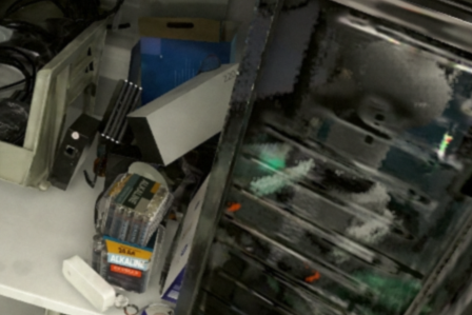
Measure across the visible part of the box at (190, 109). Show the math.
True span ~ 7.4 cm
Opposite edges: (177, 86), (207, 139)
Apparent span = sqrt((207 - 177)**2 + (139 - 86)**2) = 61 px
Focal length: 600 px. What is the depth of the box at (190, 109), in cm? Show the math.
Distance = focal length * true span / apparent span = 600 * 7.4 / 61 = 72.8 cm
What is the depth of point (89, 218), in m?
0.742
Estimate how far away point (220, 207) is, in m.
0.456
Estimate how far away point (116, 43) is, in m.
0.846
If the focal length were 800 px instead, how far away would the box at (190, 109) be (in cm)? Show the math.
Distance = focal length * true span / apparent span = 800 * 7.4 / 61 = 97.0 cm
